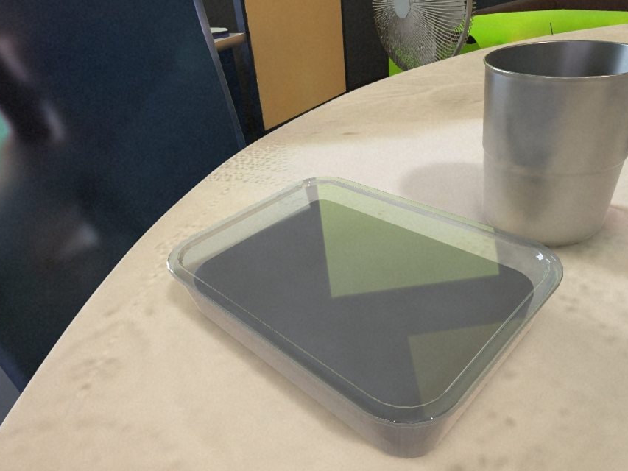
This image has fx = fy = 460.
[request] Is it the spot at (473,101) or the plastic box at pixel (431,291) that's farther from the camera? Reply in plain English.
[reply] The spot at (473,101) is the more distant one.
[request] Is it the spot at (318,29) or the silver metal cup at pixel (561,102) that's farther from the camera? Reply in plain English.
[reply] The spot at (318,29) is the more distant one.
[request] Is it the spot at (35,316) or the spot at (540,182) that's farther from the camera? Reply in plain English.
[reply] The spot at (35,316) is the more distant one.
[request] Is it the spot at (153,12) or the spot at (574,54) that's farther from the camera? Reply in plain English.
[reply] The spot at (153,12) is the more distant one.
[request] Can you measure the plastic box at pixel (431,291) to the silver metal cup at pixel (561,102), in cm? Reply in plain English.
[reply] I get 9.3 centimetres.
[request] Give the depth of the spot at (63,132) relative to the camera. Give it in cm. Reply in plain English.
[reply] That's 59.2 centimetres.
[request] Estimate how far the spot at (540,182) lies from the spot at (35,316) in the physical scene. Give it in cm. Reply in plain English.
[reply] It comes to 58.8 centimetres.
